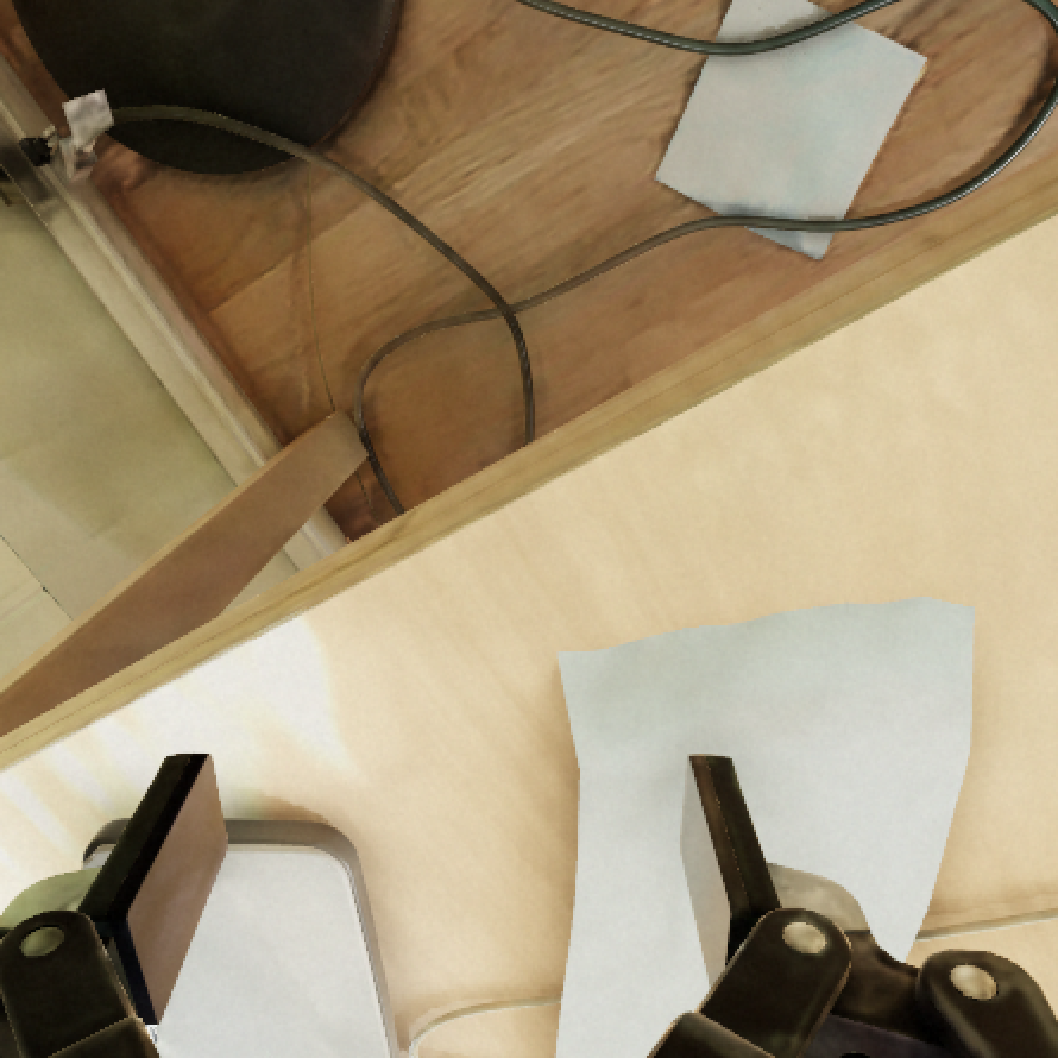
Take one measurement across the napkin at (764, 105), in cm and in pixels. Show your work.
True size ≈ 16.0 cm
Opposite edges: (701, 74), (872, 160)
Size in pixels = √((872 − 701)² + (160 − 74)²) = 191 px
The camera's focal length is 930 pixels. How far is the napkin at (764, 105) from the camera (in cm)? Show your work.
Distance = focal length × true size ÷ size in pixels = 930 × 16.0 ÷ 191 = 77.9 cm
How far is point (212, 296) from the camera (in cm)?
92.7
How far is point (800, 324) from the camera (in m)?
0.162
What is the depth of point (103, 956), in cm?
11.3
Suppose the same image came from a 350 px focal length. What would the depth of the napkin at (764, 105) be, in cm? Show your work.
Distance = focal length × true size ÷ size in pixels = 350 × 16.0 ÷ 191 = 29.3 cm
